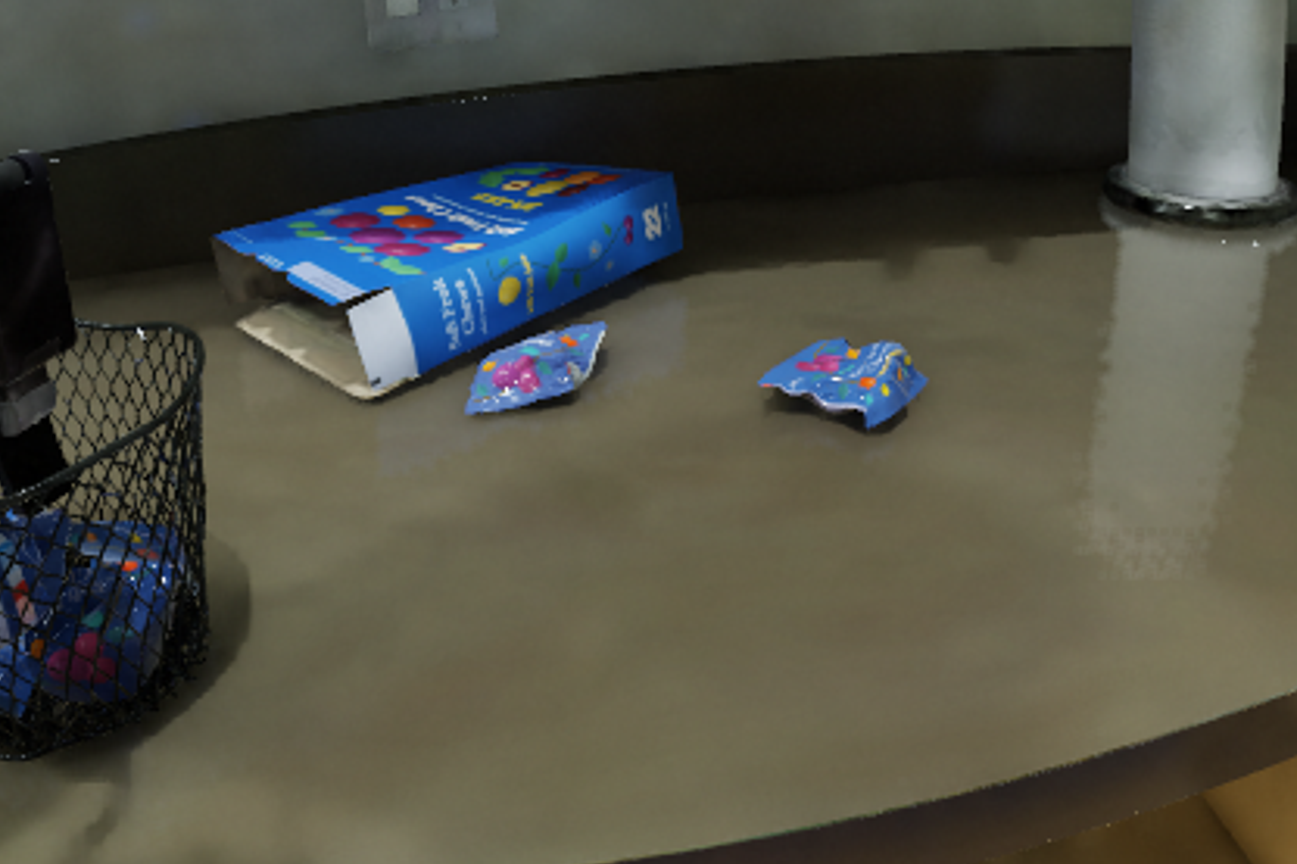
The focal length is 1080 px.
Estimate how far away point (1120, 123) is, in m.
0.865
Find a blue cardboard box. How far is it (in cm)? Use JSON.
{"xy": [484, 276], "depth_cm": 59.9}
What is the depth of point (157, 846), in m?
0.291
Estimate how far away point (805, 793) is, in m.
0.295
